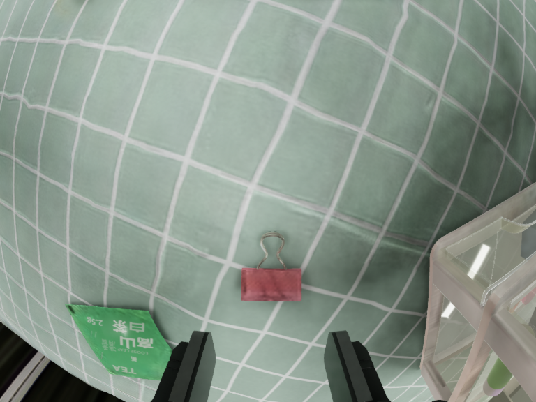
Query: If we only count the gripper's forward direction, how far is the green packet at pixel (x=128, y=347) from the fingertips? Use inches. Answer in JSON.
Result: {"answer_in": 1.8}
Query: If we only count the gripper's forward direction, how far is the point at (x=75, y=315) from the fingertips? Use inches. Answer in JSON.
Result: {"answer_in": 2.0}
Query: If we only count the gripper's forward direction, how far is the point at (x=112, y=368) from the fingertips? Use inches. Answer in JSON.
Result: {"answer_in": 2.0}
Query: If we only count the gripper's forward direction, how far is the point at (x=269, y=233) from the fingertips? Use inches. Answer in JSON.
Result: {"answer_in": 2.0}
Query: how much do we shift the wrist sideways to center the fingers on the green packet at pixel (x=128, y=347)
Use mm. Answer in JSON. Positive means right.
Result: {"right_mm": -114}
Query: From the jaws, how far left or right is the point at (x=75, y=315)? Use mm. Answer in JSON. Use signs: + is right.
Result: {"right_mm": -170}
